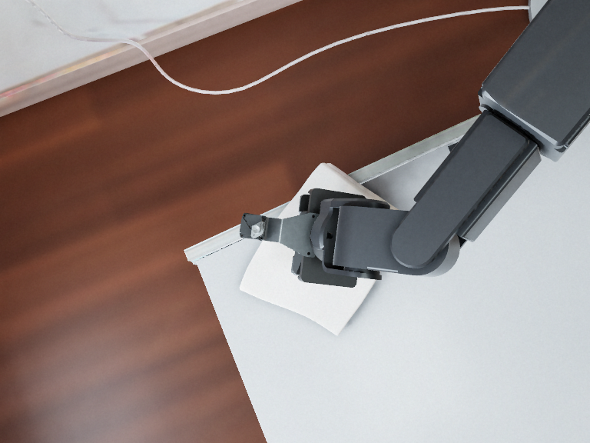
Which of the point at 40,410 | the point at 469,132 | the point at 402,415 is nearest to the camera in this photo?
the point at 469,132

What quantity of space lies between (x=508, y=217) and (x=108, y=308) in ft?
3.421

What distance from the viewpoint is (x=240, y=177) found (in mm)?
1609

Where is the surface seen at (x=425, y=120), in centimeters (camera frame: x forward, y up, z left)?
(162.5, 25.1, -32.5)

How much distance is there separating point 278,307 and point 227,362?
0.759 m

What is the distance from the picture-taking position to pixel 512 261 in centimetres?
86.1

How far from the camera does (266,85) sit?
1.632m

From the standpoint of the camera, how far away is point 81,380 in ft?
5.117

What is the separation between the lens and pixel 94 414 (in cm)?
155.2

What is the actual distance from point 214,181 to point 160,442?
63.4 centimetres

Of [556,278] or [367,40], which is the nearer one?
[556,278]

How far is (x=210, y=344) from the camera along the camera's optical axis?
61.78 inches

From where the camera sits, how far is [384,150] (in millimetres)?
1617

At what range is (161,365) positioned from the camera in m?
1.564

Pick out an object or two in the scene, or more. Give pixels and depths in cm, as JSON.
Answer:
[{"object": "white power cord", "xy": [155, 63], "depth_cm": 153.6}]

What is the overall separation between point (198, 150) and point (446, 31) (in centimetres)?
69.0

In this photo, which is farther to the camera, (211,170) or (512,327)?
(211,170)

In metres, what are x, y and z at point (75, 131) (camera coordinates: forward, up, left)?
(1.619, 0.223, 0.543)
